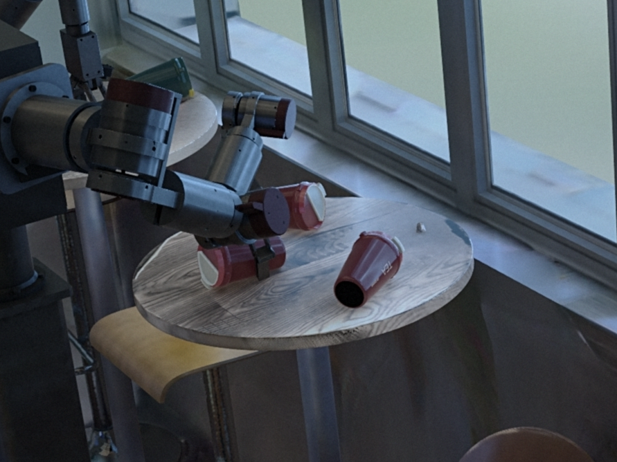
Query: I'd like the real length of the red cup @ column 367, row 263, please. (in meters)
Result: Probably 0.13m.
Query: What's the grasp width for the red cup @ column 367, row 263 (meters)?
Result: I'd put it at 0.08m.
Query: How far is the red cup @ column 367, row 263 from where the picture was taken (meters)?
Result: 3.46m or so.
